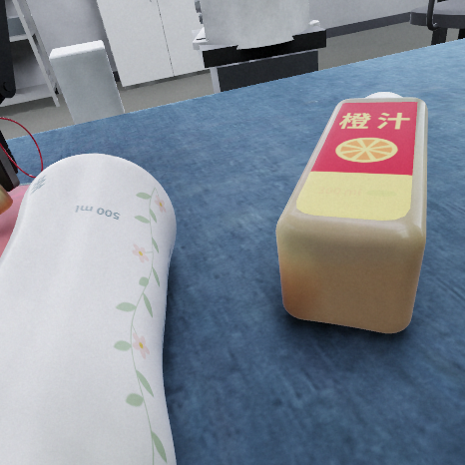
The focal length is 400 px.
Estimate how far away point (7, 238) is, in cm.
22.3
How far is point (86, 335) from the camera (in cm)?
9.0
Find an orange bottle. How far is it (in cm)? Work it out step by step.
Pixel: (351, 236)
Edges: (282, 212), (426, 216)
Size in pixels = √((426 − 282)² + (216 − 212)²) = 144 px
Real size ≈ 4.5 cm
Depth = focal length × real size / size in pixels = 400 × 4.5 / 144 = 12.5 cm
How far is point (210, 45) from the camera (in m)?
0.547
